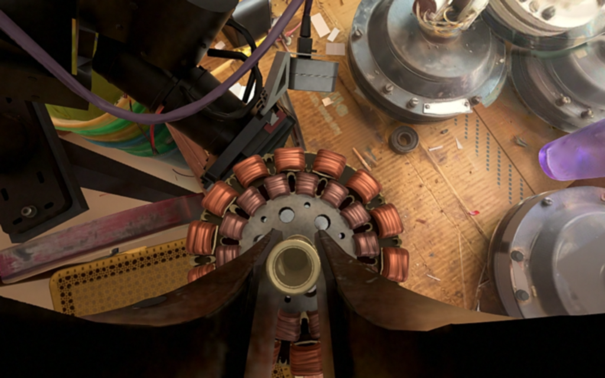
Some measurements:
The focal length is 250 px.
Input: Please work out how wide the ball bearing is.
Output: 37 mm
